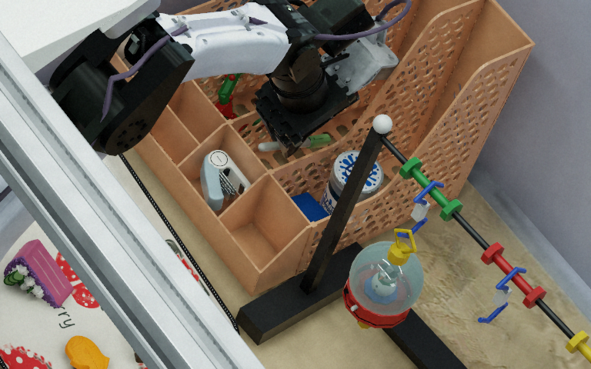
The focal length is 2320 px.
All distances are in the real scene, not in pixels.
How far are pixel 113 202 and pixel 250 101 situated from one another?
4.617 ft

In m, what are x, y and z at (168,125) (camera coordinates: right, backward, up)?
(-0.145, -2.644, 0.067)

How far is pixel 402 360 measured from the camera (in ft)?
8.461

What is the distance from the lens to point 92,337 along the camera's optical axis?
8.155 ft

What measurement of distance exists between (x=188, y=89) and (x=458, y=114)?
0.314 meters

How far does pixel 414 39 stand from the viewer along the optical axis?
2.708 meters

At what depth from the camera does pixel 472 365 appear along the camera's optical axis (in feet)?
8.530

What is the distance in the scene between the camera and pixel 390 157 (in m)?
2.751

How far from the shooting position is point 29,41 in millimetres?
1411

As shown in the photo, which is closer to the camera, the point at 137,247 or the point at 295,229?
the point at 137,247

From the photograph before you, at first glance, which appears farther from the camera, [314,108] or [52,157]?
[314,108]

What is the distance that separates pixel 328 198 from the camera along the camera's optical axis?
8.680 ft

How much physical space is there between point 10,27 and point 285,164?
1.186m

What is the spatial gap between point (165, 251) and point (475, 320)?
1339 mm

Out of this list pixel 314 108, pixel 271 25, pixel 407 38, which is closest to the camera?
pixel 271 25

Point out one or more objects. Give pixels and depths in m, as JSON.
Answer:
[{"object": "clear globe ornament", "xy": [401, 274], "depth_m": 2.420}, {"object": "hanging rack", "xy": [269, 321], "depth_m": 2.530}, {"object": "hook", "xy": [420, 204], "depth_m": 2.355}]

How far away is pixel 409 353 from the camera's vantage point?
2575mm

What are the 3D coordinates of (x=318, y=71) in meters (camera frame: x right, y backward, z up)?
(0.025, -2.493, 0.121)
